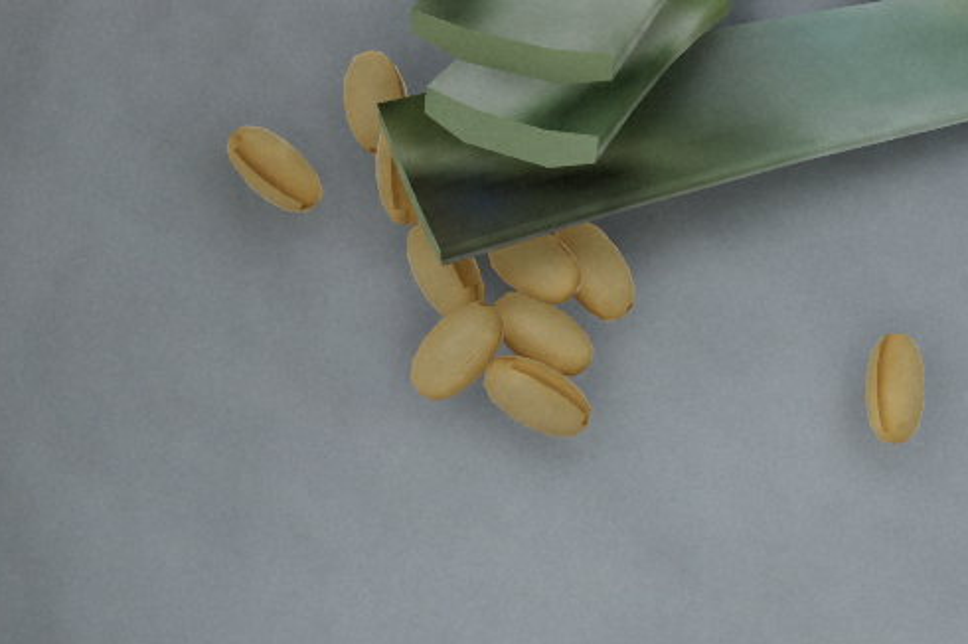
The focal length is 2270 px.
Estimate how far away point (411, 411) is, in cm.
27.5
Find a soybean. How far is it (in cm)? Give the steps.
Position in the image: (469, 338)
Edges: (419, 394), (493, 308)
Size in the image = √((493 − 419)² + (394 − 308)²) = 113 px
True size ≈ 1.4 cm
Distance from the camera = focal length × true size / size in the image = 2270 × 1.4 / 113 = 28.1 cm
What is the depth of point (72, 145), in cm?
28.4
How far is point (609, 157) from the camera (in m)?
0.264
